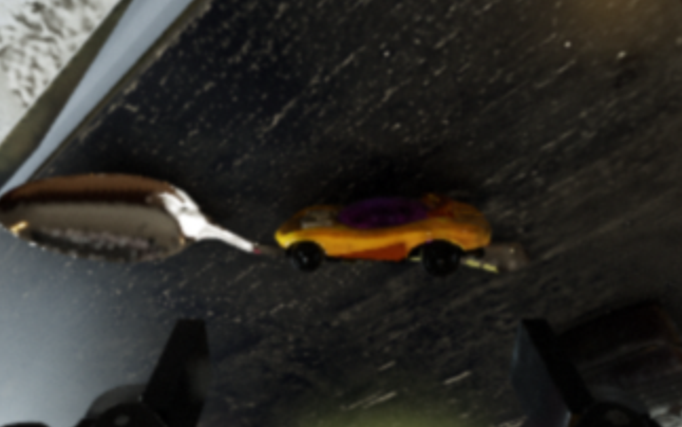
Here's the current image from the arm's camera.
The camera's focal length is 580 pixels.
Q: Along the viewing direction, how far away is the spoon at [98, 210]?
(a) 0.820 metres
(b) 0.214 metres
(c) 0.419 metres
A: b
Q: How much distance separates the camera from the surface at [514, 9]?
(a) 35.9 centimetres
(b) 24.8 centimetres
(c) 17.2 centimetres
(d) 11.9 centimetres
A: c
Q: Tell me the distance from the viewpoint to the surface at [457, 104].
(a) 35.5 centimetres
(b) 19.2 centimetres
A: b
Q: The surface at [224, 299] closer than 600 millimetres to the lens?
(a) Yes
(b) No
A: a
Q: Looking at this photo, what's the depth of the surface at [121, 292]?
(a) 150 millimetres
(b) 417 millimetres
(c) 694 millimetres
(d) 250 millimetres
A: d
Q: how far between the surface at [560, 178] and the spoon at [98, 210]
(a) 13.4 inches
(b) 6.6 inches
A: b
